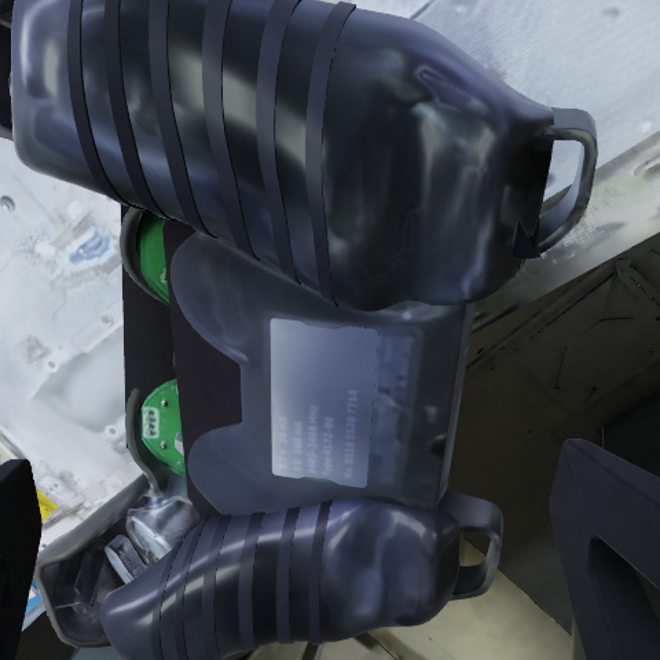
fingers to the black ribbed grip at (315,180) forward along the approach axis: 17 mm
lateral gap from the jaws to the black ribbed grip at (315,180): right 3 mm
distance from camera to the spot at (550,193): 158 mm
the black ribbed grip at (315,180) above/below tool axis (wrist cam): up 42 mm
TCP lateral offset to the spot at (550,193): right 53 mm
Up/down to aim the fingers at the spot at (550,193) (camera frame): up
